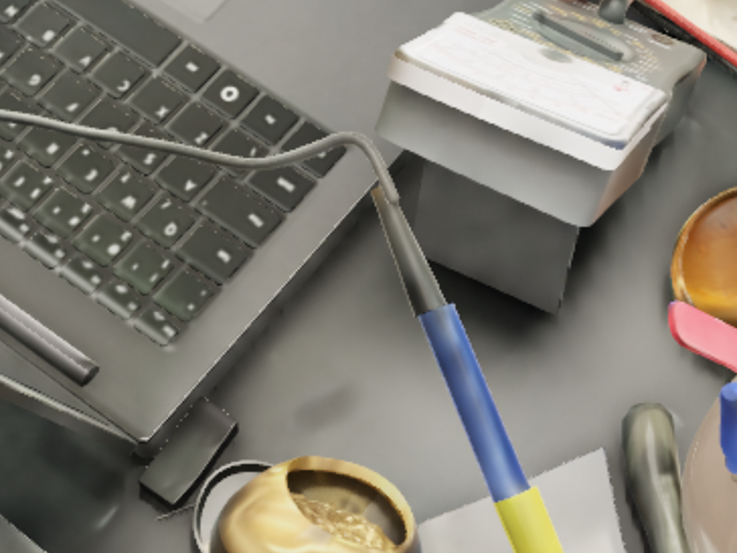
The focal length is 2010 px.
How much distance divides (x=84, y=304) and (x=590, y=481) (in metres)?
0.189

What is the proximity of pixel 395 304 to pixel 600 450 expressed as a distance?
9.6 centimetres

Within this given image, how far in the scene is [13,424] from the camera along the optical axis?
71.0cm

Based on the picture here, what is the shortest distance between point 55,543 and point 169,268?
0.347 feet

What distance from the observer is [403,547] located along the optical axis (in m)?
0.627

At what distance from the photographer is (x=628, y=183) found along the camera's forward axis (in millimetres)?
680

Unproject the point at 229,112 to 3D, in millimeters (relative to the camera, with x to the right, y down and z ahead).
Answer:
(-52, -61, 754)

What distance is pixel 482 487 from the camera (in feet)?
2.286

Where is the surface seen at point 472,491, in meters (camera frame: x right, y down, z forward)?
(0.036, 0.074, 0.696)

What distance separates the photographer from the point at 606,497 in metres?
0.679

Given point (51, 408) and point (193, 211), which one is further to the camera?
point (193, 211)

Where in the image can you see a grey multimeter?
[574,88]

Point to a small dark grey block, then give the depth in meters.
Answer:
(199, 446), 0.697 meters

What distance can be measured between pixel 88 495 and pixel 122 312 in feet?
0.215

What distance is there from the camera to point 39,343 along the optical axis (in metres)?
0.704

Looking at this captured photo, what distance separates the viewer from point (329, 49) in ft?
2.523

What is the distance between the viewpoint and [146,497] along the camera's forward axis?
0.697 m
